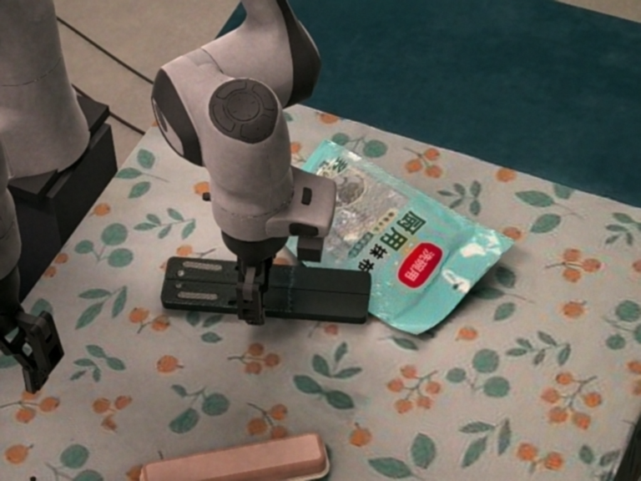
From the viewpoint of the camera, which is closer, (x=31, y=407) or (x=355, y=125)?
(x=31, y=407)

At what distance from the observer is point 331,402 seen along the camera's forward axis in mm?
2005

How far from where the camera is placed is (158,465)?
1923mm

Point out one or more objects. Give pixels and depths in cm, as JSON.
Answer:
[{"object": "flat black bar", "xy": [285, 286], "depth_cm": 209.0}]

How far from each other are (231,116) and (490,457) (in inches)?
18.25

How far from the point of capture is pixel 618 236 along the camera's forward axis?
2.156 m

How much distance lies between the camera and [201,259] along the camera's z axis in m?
2.116

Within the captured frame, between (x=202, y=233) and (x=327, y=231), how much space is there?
0.295 meters

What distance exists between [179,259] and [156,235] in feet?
0.240

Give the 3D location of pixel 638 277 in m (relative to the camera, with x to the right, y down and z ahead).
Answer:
(0.365, 0.043, 2.113)

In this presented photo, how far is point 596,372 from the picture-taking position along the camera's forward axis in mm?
2022

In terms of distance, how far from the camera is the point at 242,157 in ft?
5.953

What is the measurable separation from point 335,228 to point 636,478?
1.460 feet

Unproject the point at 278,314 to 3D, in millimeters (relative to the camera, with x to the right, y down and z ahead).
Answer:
(-48, 83, 2079)

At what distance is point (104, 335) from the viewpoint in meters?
2.078

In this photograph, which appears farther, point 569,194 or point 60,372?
point 569,194

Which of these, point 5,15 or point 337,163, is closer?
point 5,15

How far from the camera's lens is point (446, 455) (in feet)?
6.405
